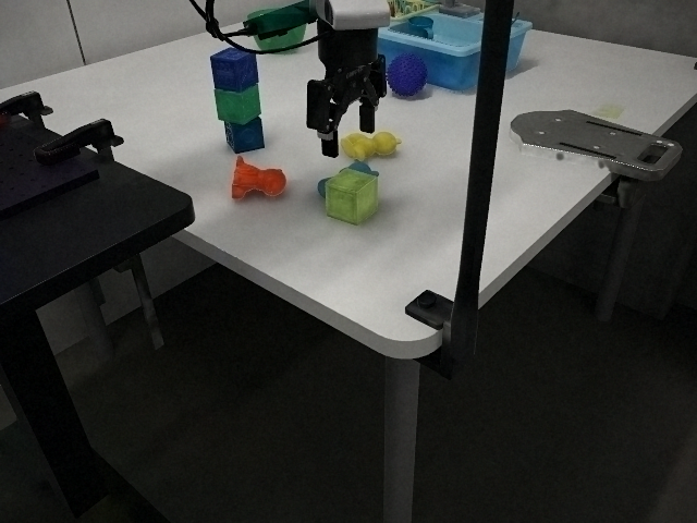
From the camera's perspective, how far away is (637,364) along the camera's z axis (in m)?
1.664

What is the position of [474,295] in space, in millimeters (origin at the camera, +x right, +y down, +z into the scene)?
(131, 36, 645)

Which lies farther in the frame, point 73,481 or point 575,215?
point 73,481

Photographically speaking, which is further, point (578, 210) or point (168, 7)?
point (168, 7)

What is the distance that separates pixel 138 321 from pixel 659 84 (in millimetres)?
1505

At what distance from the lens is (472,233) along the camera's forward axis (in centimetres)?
59.8

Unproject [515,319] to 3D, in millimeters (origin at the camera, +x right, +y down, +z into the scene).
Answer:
(492, 172, 1825)

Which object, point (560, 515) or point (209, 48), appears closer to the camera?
point (560, 515)

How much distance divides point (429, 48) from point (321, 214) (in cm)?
54.8

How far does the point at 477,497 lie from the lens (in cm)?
134.9

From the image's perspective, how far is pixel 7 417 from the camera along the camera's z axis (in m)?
1.568

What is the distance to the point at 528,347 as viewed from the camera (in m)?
1.729

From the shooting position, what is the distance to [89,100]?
1312mm

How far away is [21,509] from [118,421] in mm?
425

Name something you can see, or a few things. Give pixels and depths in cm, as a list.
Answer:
- navy blue block [236, 142]: 106.7 cm
- royal blue block [227, 75]: 101.1 cm
- orange toy [244, 178]: 92.0 cm
- yellow toy [357, 150]: 102.9 cm
- dark blue spiky ball [410, 77]: 123.0 cm
- grey metal plate [579, 148]: 101.4 cm

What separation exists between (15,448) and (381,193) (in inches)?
35.81

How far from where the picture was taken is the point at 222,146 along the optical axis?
1.105m

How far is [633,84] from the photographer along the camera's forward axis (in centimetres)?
130.9
